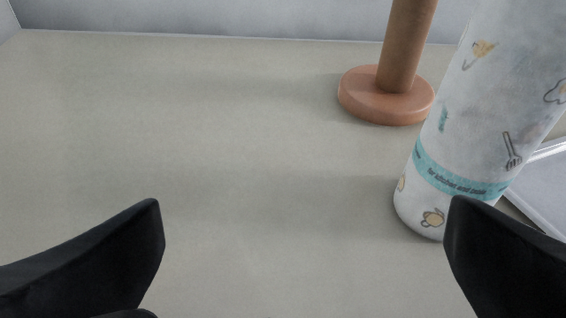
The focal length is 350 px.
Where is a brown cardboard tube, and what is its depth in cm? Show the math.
Position in the image: (395, 49)
Edge pixels: (384, 37), (423, 49)
Apparent span = √((423 - 384)² + (49 - 37)²) = 41 px
True span ≈ 4.8 cm
Distance = focal length · true span / apparent span = 350 · 4.8 / 41 = 41.0 cm
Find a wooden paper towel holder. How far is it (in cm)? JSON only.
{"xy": [412, 108], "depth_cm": 44.2}
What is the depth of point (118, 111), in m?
0.45
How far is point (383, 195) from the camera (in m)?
0.36
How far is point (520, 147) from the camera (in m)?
0.24
